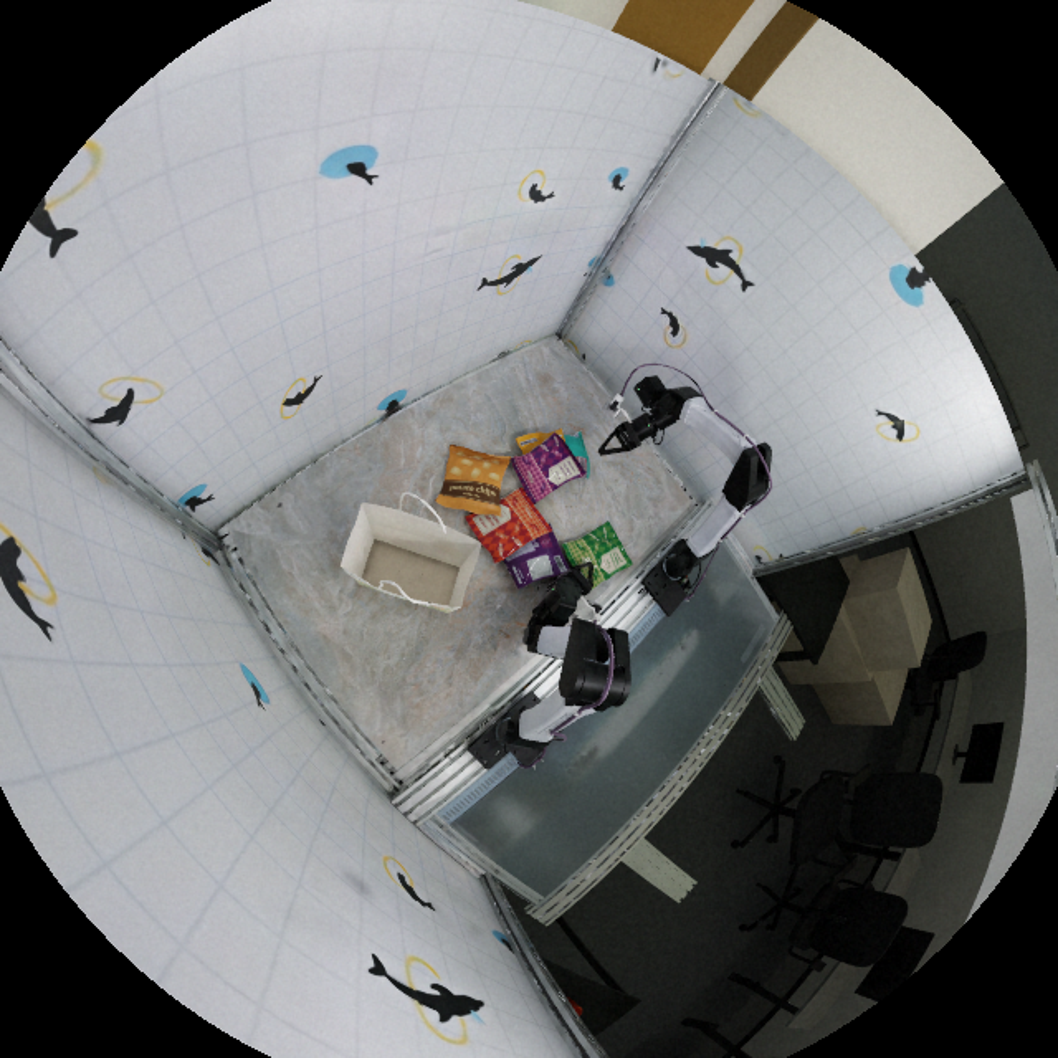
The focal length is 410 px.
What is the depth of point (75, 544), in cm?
23.5
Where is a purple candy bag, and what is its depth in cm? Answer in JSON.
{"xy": [536, 561], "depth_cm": 94.1}
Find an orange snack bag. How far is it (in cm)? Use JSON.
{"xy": [468, 481], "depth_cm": 94.5}
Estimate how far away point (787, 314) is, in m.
0.70
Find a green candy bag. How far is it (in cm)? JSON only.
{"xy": [614, 557], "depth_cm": 102.5}
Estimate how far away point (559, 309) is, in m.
1.12
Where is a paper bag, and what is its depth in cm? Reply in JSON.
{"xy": [415, 562], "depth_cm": 88.6}
